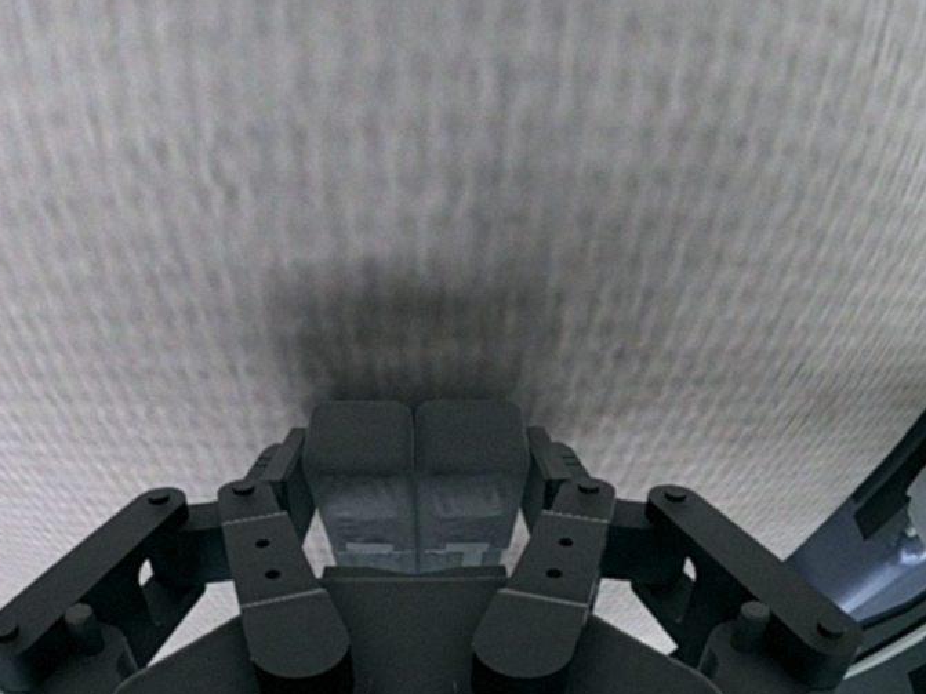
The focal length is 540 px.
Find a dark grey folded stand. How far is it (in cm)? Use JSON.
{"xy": [377, 501], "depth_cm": 14.0}
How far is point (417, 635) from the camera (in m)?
0.069
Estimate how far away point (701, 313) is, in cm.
13.8
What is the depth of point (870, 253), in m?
0.123
